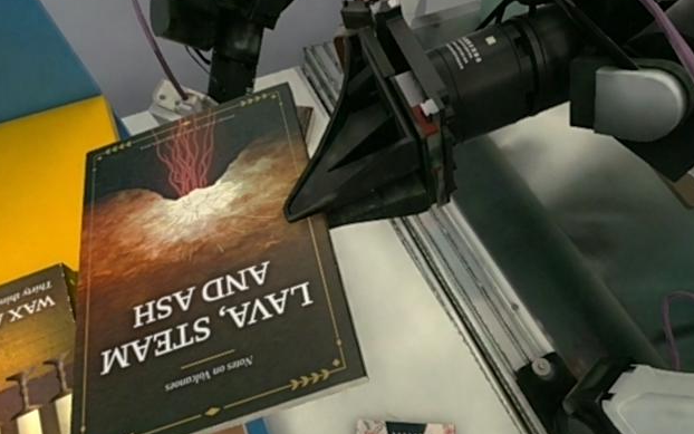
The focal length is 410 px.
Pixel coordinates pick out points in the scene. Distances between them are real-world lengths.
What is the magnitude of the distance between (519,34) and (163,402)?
0.871 feet

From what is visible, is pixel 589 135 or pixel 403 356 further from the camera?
pixel 589 135

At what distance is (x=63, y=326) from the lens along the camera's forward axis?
0.288 meters

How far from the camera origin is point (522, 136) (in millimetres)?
814

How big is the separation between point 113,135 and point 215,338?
33.7 centimetres

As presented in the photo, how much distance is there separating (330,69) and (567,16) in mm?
766

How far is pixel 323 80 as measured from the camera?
3.117 ft

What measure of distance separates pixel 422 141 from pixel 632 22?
0.126m

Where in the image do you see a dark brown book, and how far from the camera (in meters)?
(192, 288), 0.228 meters

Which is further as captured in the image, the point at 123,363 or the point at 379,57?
the point at 379,57

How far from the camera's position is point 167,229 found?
256mm

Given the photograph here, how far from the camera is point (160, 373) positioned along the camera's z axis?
0.204 m

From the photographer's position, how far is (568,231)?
677mm

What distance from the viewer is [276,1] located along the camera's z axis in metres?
0.537

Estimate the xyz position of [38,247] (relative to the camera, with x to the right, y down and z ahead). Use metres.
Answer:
(-0.260, 0.036, 0.389)

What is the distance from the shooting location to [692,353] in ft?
1.753

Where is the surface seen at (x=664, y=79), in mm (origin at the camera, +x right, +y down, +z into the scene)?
(138, -55, 177)

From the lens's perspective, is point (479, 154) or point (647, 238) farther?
point (479, 154)
